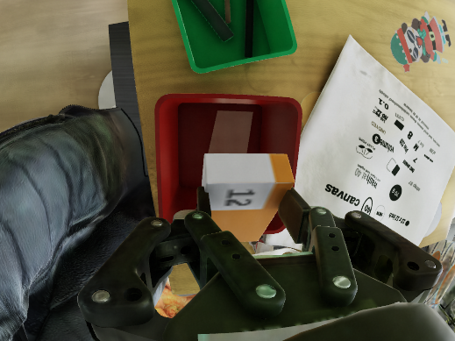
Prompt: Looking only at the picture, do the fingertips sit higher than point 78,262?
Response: yes

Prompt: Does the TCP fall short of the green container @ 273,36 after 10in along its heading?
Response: no

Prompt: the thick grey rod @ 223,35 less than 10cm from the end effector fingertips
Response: no

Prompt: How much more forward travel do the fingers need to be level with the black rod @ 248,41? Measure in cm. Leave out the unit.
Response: 15

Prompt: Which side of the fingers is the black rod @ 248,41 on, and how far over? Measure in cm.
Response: right: 3

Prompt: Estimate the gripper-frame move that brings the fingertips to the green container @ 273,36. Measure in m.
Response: right: 0.06, then up: 0.13, then forward: 0.14

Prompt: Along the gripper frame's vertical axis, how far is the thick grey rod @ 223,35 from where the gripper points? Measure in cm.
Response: up: 13

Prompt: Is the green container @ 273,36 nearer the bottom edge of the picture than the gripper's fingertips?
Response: no

